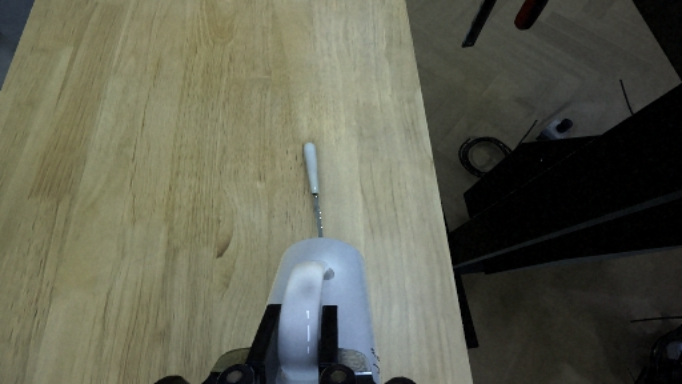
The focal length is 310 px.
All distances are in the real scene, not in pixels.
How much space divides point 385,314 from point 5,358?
348 millimetres

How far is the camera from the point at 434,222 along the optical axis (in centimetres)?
33.2

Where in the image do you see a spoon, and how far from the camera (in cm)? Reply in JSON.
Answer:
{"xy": [308, 152], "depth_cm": 34.2}

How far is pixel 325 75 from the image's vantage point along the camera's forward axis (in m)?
0.39

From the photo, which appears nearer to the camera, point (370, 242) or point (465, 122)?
point (370, 242)

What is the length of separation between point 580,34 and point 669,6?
4.881ft

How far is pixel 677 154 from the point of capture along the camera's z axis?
26.5 cm

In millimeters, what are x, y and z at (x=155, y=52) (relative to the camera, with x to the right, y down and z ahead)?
(-241, -180, 399)

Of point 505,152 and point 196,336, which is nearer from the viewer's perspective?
point 196,336

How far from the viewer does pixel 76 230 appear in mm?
319

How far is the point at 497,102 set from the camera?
1205 mm

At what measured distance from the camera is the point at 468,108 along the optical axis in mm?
1193

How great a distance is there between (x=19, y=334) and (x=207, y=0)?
439 millimetres

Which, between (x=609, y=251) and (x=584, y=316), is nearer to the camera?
(x=609, y=251)

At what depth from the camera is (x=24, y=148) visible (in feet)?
1.14

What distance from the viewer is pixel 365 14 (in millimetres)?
432

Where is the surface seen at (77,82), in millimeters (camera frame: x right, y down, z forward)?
(-325, -136, 381)

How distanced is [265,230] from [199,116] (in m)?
0.16
